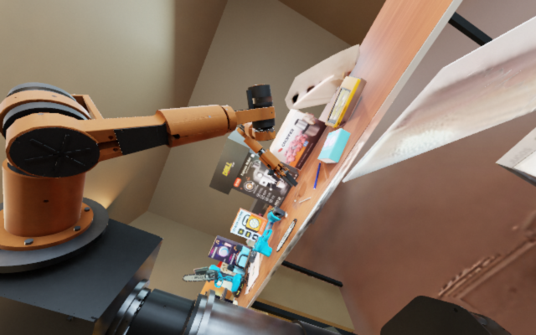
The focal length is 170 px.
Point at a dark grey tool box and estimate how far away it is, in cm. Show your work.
Location: (231, 157)
Opposite edges: (220, 155), (241, 165)
Span in the image = sqrt((241 - 220)**2 + (165 - 155)**2) = 23 px
True span ~ 12.9 cm
Depth = focal length * true span / span in the image = 170 * 12.9 / 23 = 95.3 cm
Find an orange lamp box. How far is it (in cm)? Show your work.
Location: (243, 227)
Opposite edges: (244, 236), (253, 213)
Span in the image = sqrt((253 - 244)**2 + (236 - 213)**2) = 25 px
True span ~ 16.8 cm
Depth = focal length * true span / span in the image = 170 * 16.8 / 25 = 114.2 cm
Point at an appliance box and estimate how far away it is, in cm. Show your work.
Location: (294, 139)
Opposite edges: (282, 162), (311, 113)
Span in the image = sqrt((311 - 282)**2 + (162 - 113)**2) = 57 px
True span ~ 30.8 cm
Depth = focal length * true span / span in the image = 170 * 30.8 / 57 = 91.9 cm
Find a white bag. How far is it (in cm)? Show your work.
Location: (329, 72)
Opposite edges: (316, 64), (334, 94)
Span in the image = sqrt((334 - 316)**2 + (94 - 64)**2) = 35 px
True span ~ 20.9 cm
Depth = focal length * true span / span in the image = 170 * 20.9 / 35 = 101.5 cm
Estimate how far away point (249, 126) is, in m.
0.565
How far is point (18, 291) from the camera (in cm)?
25.0
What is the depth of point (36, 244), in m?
0.268
